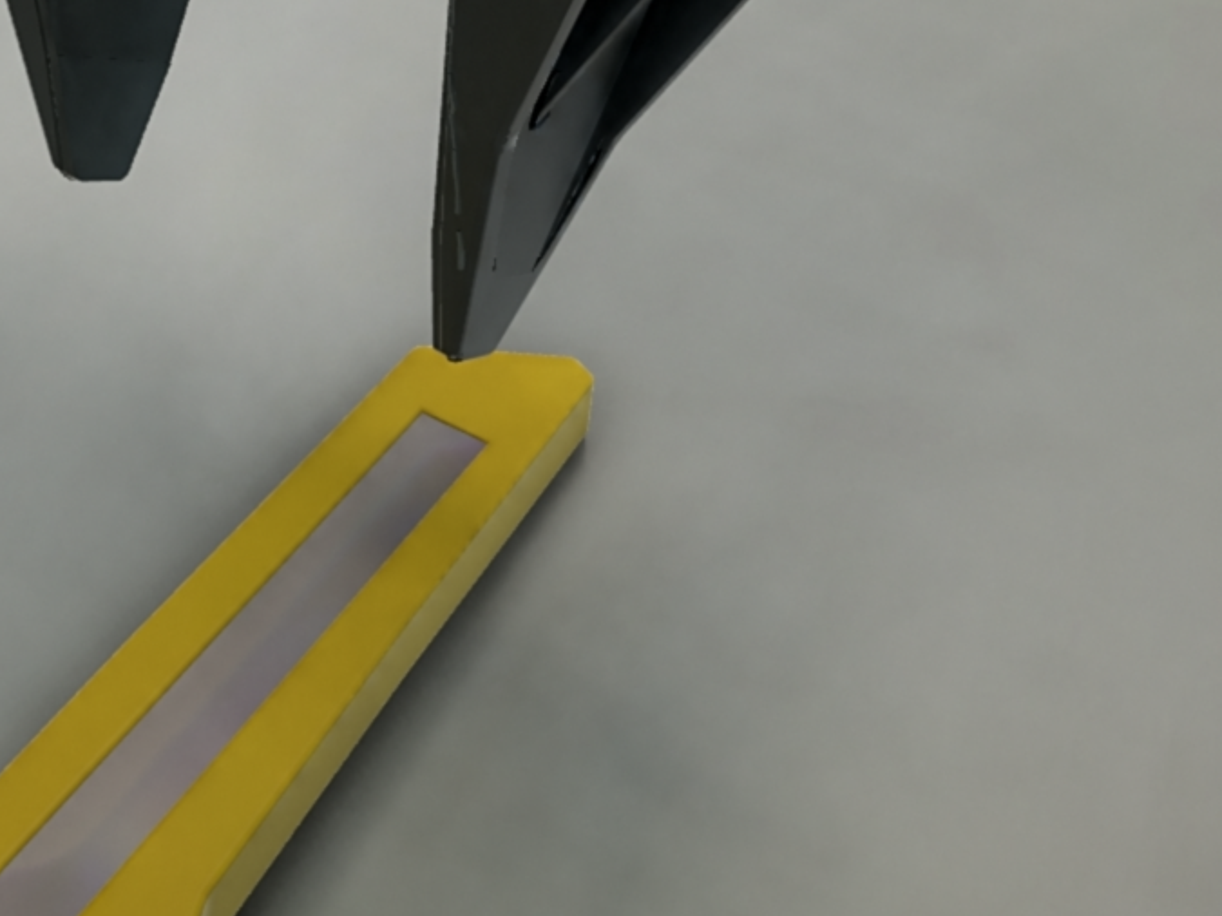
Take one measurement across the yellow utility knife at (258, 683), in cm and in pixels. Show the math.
Physical size ≈ 2.8 cm
Edges: (168, 597), (342, 763)
Apparent size = √((342 − 168)² + (763 − 597)²) = 240 px
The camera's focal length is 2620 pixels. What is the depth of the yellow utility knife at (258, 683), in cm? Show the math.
Depth = focal length × physical size ÷ apparent size = 2620 × 2.8 ÷ 240 = 30.6 cm
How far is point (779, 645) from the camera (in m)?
0.32
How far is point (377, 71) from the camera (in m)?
0.39
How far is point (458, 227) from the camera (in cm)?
26.1
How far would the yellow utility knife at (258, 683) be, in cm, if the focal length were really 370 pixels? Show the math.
Depth = focal length × physical size ÷ apparent size = 370 × 2.8 ÷ 240 = 4.3 cm
